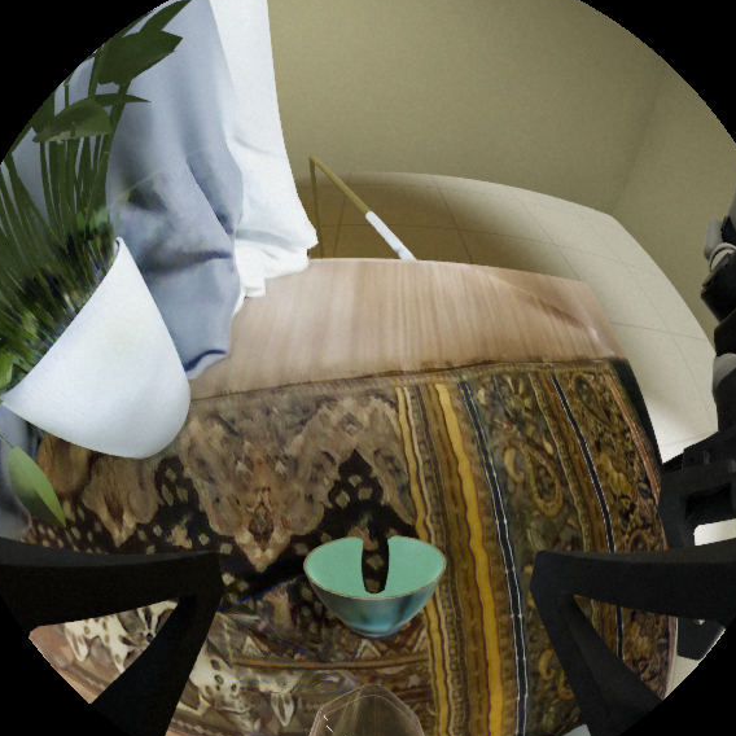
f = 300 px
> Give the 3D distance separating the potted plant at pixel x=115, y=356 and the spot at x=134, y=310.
1.3 in
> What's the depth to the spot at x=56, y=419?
4.3 in
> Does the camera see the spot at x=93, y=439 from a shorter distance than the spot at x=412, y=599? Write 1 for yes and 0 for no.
0
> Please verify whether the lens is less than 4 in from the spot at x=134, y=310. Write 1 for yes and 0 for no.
0
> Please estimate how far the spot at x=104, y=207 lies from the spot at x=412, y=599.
11.1 in
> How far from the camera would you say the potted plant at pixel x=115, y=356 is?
5.3 in
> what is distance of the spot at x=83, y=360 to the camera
4.4 in
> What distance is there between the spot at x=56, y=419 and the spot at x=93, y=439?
1.6 in
